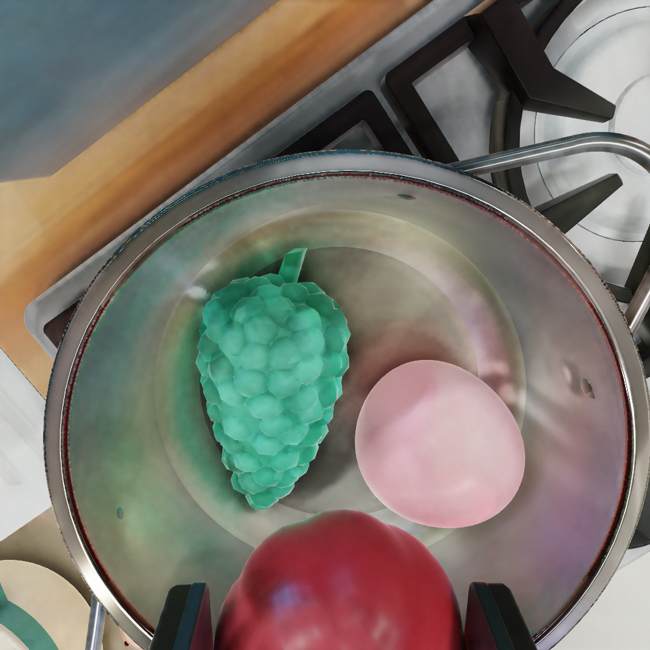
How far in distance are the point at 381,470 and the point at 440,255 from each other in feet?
0.217

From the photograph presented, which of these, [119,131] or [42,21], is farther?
[119,131]

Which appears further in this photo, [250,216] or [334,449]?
[334,449]

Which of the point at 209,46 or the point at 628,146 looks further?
the point at 209,46

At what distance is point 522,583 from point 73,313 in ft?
0.408

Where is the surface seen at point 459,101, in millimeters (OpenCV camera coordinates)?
(45, -75, 172)

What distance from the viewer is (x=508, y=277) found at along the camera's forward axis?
0.434ft

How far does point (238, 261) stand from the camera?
15.8cm

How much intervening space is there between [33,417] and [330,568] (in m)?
0.166

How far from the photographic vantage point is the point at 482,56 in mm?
162

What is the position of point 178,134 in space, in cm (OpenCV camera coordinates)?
(-5.3, -6.9, 18.7)

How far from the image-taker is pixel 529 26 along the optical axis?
0.492 ft

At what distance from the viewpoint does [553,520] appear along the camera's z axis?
0.434 ft

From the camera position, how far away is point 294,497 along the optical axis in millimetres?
177

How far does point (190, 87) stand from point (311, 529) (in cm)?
15.7

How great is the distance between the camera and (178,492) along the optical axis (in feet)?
0.512

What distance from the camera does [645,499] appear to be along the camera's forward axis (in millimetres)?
176
